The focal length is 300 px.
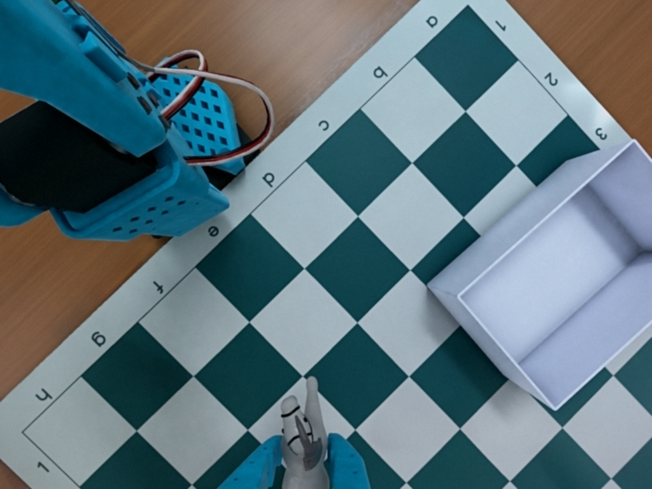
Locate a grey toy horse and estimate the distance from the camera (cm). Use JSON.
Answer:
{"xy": [305, 433], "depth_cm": 11.3}

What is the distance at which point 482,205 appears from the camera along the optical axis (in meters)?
0.227

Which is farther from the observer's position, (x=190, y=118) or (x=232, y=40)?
(x=232, y=40)

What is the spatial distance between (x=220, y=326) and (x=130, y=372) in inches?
2.89

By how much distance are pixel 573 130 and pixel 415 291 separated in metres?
0.175

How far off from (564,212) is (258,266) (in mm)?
236

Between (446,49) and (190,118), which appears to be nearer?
(190,118)

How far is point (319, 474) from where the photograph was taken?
5.07 inches

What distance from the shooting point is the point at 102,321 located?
217 millimetres

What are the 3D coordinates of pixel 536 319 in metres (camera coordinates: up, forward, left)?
(-0.057, 0.227, -0.161)

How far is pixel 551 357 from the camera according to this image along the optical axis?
210mm

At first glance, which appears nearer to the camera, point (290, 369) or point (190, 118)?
point (190, 118)

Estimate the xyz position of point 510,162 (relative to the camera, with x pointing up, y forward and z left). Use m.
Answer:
(0.063, 0.228, -0.142)

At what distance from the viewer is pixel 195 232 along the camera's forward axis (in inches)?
8.63

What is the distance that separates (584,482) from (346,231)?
0.888 feet

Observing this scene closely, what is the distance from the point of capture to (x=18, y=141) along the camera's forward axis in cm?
8.7

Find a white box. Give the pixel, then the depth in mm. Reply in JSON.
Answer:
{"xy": [587, 253], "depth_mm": 228}

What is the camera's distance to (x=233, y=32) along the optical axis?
22.2 centimetres

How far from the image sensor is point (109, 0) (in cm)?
21.8
